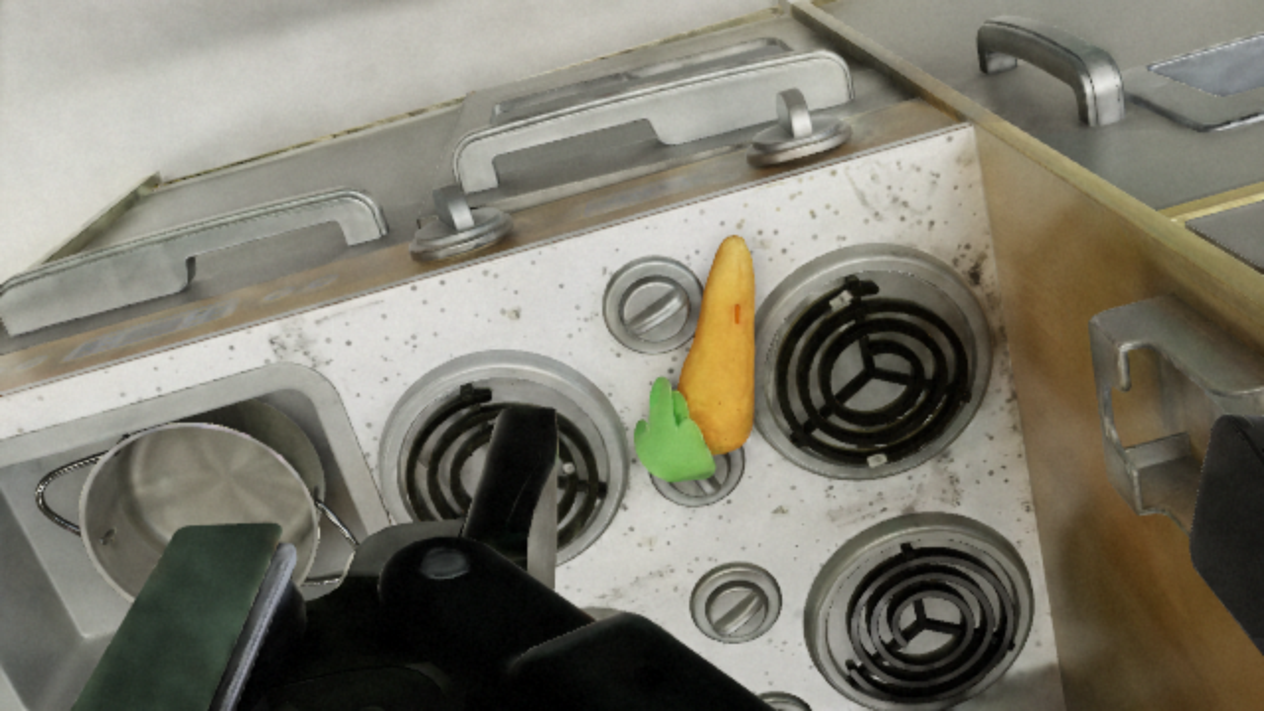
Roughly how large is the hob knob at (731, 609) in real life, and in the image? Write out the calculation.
Physical size ≈ 3.6 cm
Endpoints: (705, 609), (768, 609)
Size in the image = 768 - 705 = 63 px
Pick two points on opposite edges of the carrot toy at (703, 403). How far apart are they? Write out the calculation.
Physical size ≈ 11.0 cm
Endpoints: (667, 481), (756, 293)
Size in the image = sqrt((756 - 667)^2 + (481 - 293)^2) = 208 px
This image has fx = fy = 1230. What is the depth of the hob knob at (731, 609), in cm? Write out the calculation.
Depth = focal length * physical size / size in the image = 1230 * 3.6 / 63 = 70.3 cm
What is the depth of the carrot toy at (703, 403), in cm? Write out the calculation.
Depth = focal length * physical size / size in the image = 1230 * 11.0 / 208 = 65.0 cm
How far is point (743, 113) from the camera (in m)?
0.737
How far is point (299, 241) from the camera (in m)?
0.801
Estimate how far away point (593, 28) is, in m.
1.139
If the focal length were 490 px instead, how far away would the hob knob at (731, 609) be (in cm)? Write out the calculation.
Depth = focal length * physical size / size in the image = 490 * 3.6 / 63 = 28.0 cm
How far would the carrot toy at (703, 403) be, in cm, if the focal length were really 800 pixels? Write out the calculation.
Depth = focal length * physical size / size in the image = 800 * 11.0 / 208 = 42.3 cm
